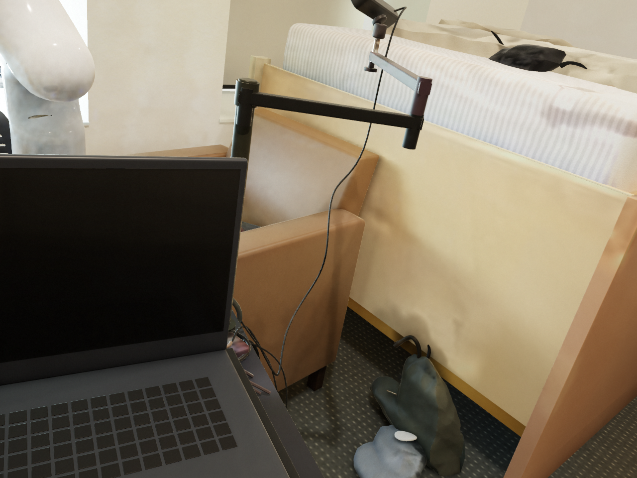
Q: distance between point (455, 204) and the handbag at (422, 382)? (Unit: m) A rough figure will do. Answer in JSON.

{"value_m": 0.6}

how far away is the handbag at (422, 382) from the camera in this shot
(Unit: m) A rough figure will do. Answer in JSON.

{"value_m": 1.7}

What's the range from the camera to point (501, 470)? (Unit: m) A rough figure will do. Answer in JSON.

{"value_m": 1.7}

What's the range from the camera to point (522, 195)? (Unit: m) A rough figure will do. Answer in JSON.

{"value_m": 1.4}

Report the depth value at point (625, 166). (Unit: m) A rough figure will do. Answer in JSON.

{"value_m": 1.2}

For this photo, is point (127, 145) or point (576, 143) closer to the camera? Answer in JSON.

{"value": "point (576, 143)"}

